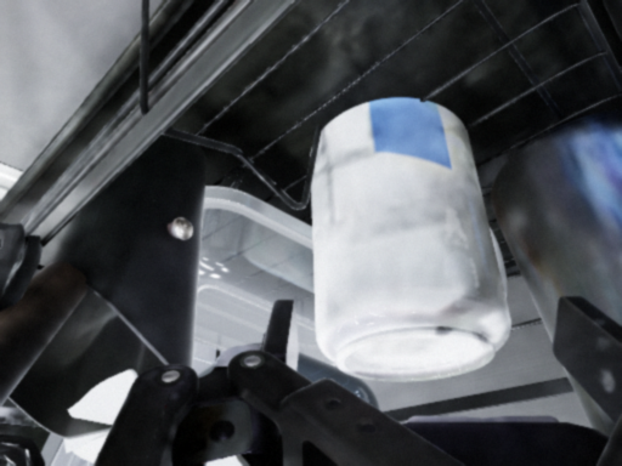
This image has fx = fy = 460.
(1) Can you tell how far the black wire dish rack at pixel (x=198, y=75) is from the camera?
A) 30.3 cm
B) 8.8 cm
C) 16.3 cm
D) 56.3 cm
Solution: B
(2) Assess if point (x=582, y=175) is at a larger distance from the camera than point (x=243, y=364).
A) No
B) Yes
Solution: B
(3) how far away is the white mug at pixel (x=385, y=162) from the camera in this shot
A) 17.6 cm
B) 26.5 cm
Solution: A
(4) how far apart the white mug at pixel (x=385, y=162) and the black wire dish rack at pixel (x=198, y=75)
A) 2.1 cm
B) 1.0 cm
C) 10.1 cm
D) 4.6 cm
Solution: C
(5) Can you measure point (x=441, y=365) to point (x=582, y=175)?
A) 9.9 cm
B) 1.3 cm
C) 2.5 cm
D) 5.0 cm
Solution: A
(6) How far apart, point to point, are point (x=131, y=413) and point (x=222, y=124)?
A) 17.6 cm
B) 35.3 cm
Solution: A
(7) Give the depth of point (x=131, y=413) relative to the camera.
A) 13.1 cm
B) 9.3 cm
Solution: B
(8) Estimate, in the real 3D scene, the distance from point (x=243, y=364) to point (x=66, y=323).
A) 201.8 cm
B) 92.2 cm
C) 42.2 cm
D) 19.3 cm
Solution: D
